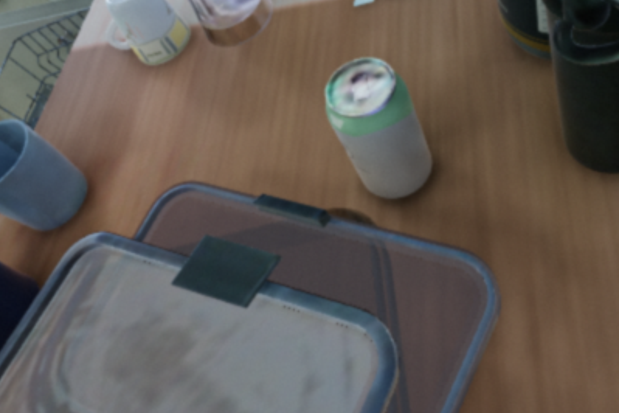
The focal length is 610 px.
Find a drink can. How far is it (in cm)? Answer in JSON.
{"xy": [380, 114], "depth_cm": 43.3}
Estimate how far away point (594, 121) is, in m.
0.420
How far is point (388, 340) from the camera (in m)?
0.375
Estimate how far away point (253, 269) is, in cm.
42.9
